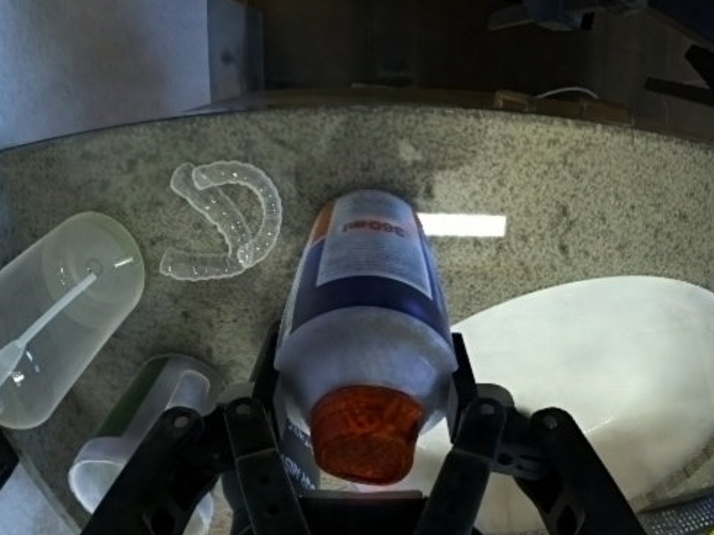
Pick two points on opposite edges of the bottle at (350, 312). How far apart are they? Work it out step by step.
Actual span ~ 5.7 cm
Endpoints: (284, 311), (447, 314)
Apparent span = sqrt((447 - 284)**2 + (314 - 311)**2) = 163 px
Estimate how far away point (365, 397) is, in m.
0.122
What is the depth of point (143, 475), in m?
0.099
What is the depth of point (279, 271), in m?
0.262
